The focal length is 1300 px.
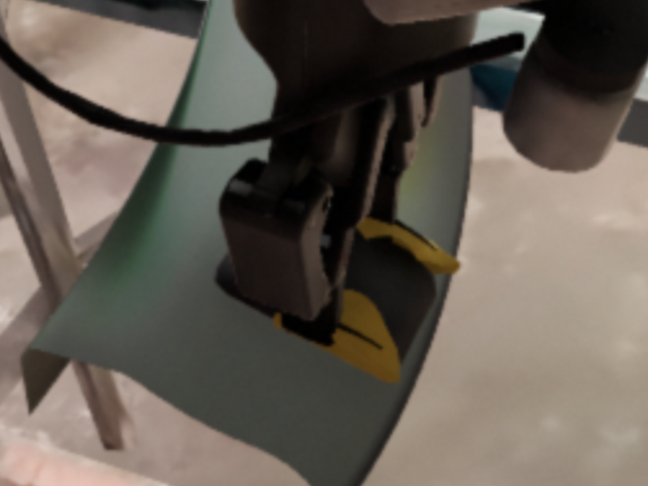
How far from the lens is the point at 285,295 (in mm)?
412

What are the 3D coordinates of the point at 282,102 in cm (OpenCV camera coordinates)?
(-1.2, -4.2, 38.9)

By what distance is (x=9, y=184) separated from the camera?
1305 millimetres

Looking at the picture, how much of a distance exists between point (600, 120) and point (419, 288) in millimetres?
186

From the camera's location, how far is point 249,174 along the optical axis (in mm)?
387

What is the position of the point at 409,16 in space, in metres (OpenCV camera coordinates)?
(0.019, -0.050, 0.295)

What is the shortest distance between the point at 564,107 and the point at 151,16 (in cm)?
44.2

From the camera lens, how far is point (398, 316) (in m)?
0.482

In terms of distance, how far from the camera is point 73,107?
1.357ft

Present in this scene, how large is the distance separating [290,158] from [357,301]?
9.5cm

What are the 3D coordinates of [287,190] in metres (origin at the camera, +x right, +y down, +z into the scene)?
(-0.011, -0.015, 0.385)

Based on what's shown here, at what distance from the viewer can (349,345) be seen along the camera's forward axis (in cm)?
46.7

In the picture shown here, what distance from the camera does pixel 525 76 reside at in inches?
12.64

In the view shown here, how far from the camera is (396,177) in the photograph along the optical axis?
0.482 m

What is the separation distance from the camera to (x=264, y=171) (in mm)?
386
